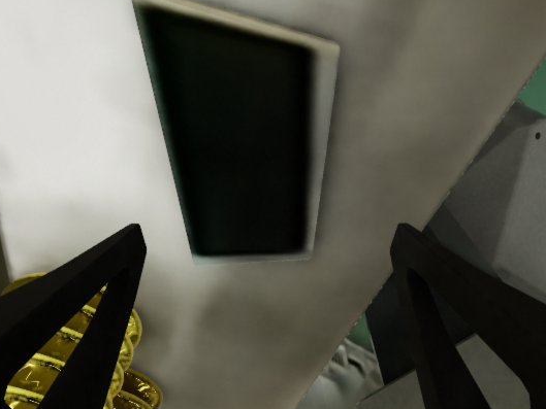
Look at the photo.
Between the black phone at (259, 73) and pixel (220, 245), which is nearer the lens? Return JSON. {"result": "black phone at (259, 73)"}
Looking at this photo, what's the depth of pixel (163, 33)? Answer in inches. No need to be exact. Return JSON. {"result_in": 5}
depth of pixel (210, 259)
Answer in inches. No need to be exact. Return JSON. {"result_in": 8}
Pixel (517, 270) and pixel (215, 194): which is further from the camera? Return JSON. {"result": "pixel (517, 270)"}
